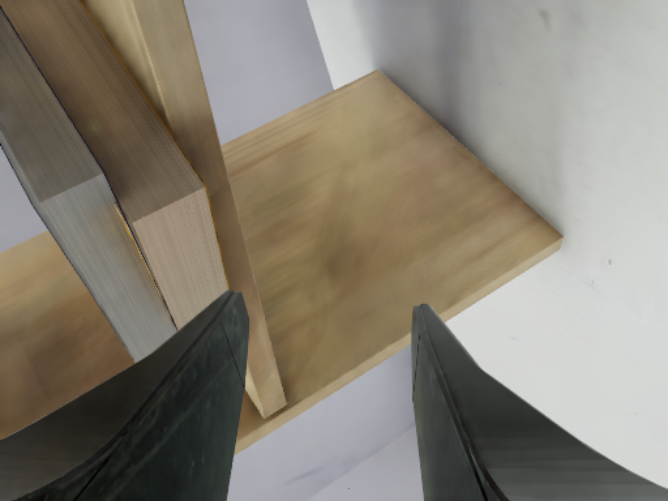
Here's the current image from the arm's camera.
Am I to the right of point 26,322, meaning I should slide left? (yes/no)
Yes
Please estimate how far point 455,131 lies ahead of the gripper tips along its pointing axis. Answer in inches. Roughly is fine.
About 11 in
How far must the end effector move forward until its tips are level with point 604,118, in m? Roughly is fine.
About 0.20 m
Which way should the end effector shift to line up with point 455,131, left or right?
Right
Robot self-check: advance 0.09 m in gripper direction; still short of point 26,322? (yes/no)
Yes
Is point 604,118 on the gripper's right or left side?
Right
